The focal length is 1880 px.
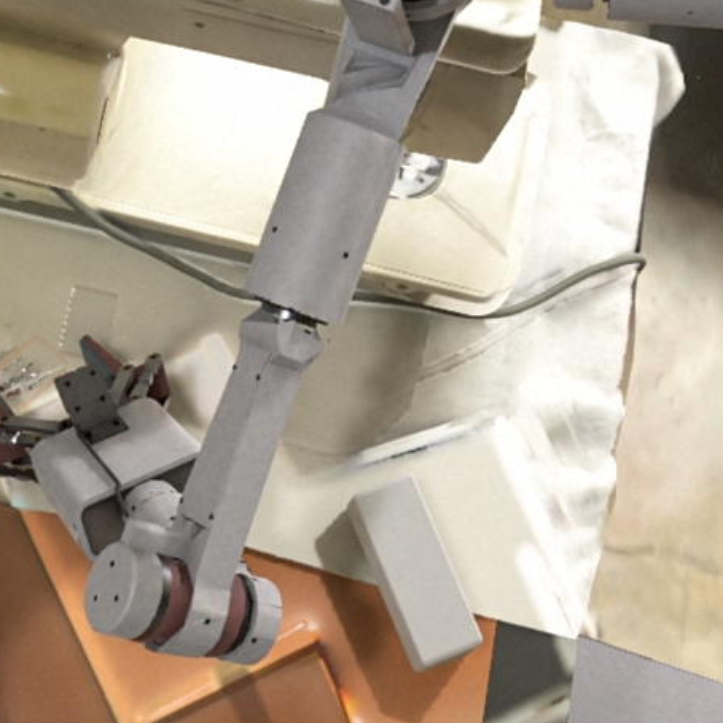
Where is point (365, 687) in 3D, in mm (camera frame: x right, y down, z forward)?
(3, 213, 1226)

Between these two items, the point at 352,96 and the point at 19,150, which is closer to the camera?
the point at 352,96

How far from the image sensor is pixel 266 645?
950mm

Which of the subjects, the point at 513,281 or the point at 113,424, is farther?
the point at 513,281

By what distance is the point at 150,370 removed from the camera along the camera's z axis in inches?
45.89

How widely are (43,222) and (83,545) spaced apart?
315mm

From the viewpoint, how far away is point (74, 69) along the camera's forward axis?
1.113 metres

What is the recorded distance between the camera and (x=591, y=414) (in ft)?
4.341

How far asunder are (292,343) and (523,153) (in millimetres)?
416

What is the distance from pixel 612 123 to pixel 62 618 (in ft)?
1.810

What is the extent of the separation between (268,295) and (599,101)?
0.568m

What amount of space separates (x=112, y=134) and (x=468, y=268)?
0.250 metres

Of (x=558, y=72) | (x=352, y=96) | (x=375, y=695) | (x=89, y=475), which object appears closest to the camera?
(x=352, y=96)

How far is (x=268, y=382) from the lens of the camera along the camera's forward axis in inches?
36.43

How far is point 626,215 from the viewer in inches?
54.49

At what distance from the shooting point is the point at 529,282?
4.428 feet

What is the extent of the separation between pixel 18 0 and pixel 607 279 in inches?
19.42

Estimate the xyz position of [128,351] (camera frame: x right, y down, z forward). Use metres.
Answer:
(-0.158, -0.007, 1.271)

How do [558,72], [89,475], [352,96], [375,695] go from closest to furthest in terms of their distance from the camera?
1. [352,96]
2. [89,475]
3. [375,695]
4. [558,72]

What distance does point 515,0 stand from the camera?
105.1 centimetres

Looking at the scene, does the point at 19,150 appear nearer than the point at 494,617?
Yes

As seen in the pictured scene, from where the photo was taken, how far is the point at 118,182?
121.4 centimetres

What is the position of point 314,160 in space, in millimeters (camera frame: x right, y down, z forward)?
(-23, -98, 917)
